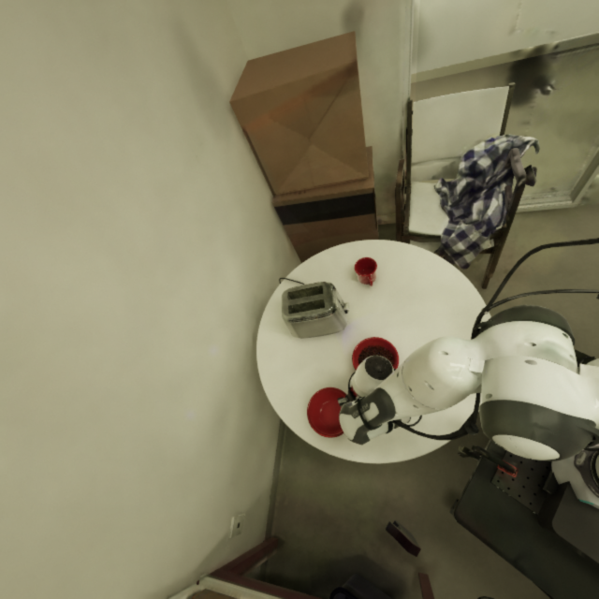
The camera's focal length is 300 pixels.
The silver toaster located at column 313, row 321 or the blue checkered cloth located at column 473, row 208: which one is nearer the camera?
The silver toaster.
Find the distance between the red mug located at column 367, row 267 and the camera.
Roughly 1.32 meters.
Range to the spot at column 106, row 356?
Roughly 0.72 meters.
What is the Euclidean distance between the chair located at column 464, row 112 and the silver toaster located at column 313, row 321?
Roughly 1.30 meters.
What's the camera's distance to the red bowl located at column 356, row 353?
Roughly 1.13 meters.
I want to know how far the red bowl located at column 356, row 353 is from the spot at column 106, row 356.
Roughly 0.79 meters.
Could you estimate how far the chair located at column 464, row 112 is from the camera?
Roughly 1.48 meters.
